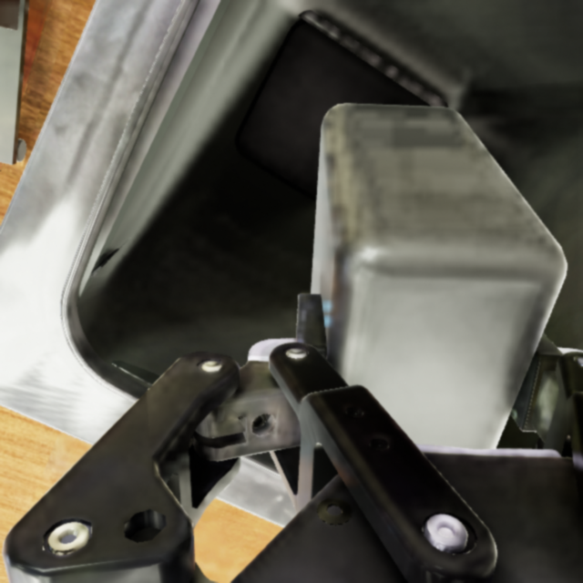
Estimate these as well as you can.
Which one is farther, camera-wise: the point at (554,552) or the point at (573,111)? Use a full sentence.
Of the point at (554,552) and the point at (573,111), the more distant from the viewpoint is the point at (573,111).
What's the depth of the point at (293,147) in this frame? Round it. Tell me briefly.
The point at (293,147) is at a depth of 1.21 m.
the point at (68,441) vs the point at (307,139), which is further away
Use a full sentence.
Depth comparison of the point at (68,441) and the point at (307,139): the farther is the point at (68,441).
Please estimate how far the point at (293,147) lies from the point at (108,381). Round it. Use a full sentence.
The distance separating the point at (293,147) and the point at (108,381) is roughly 1.00 m.
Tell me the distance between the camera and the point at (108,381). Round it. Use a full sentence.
The picture puts the point at (108,381) at a depth of 0.28 m.
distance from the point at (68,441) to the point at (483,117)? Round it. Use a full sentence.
The Euclidean distance from the point at (68,441) to the point at (483,117) measures 1.31 m.
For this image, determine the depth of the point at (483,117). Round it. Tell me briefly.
The point at (483,117) sits 0.93 m from the camera.
